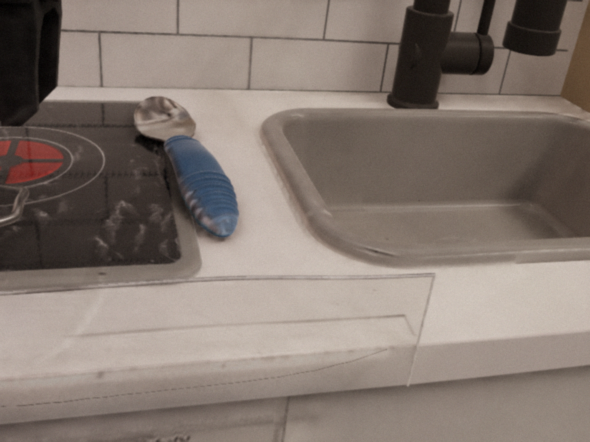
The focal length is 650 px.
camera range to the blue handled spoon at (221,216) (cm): 27.5
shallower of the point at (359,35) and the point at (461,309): point at (461,309)
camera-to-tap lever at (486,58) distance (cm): 44.6
